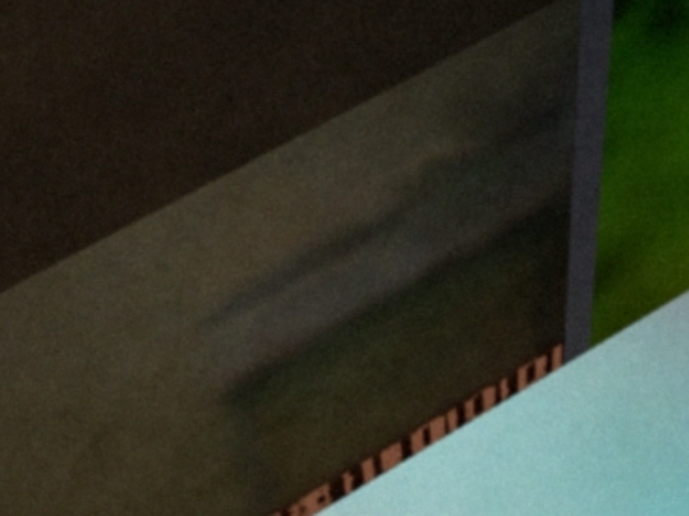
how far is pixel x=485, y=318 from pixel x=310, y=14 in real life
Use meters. approx 1.40 m
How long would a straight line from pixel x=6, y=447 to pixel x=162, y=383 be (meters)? Roughly 0.38 m.
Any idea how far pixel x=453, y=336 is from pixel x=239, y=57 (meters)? ~1.40 m
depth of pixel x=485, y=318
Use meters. Looks like 4.44 m.
